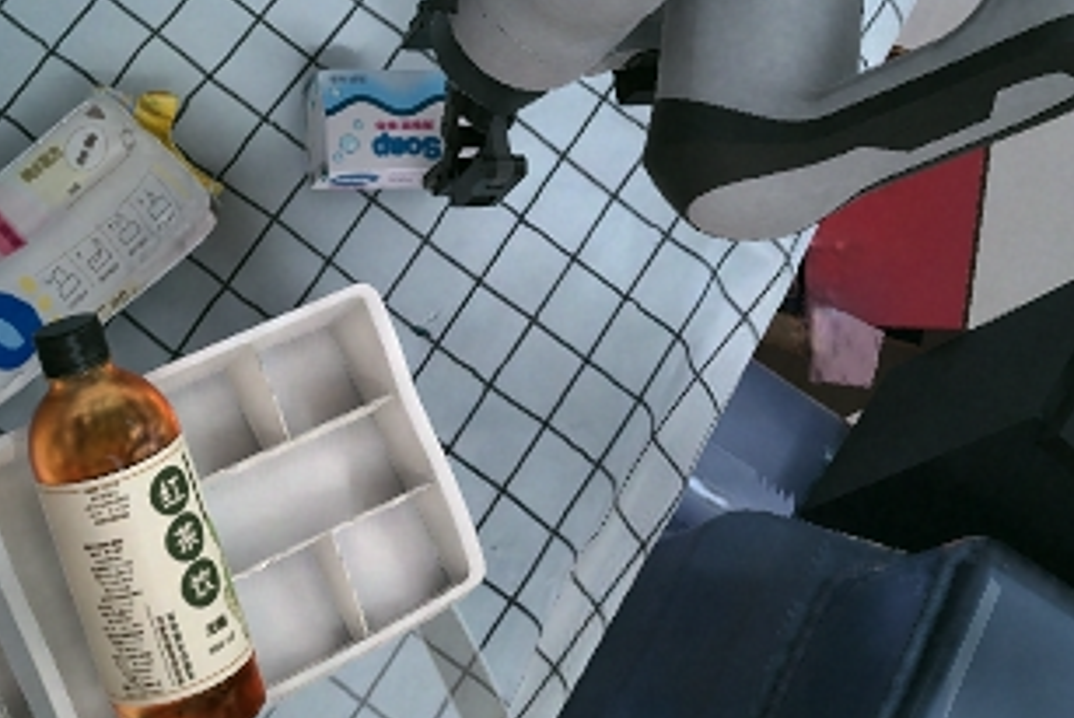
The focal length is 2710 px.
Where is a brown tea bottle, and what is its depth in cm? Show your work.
Position in the image: (124, 527)
Edges: (66, 581), (216, 531)
Size in the image = √((216 - 66)² + (581 - 531)²) = 158 px
Physical size ≈ 6.7 cm
Distance from the camera = focal length · physical size / size in the image = 2710 · 6.7 / 158 = 114.9 cm
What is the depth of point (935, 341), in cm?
224.5
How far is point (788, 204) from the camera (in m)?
1.25
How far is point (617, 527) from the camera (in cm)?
157.6
